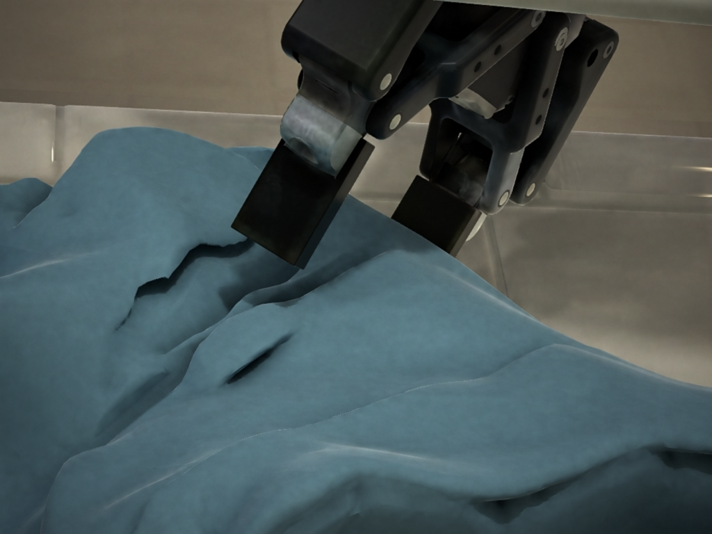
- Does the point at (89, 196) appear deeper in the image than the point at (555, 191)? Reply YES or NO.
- NO
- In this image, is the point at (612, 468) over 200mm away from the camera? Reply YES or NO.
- YES
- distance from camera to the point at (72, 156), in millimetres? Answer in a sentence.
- It's 649mm away.
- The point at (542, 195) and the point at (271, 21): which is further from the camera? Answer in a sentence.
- The more distant is the point at (271, 21).
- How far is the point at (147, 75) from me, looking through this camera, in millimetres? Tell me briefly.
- About 2153mm.
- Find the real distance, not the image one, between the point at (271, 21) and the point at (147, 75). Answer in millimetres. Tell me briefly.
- About 173mm, straight-line.
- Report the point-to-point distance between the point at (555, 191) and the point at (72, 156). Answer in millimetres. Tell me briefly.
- Just about 156mm.
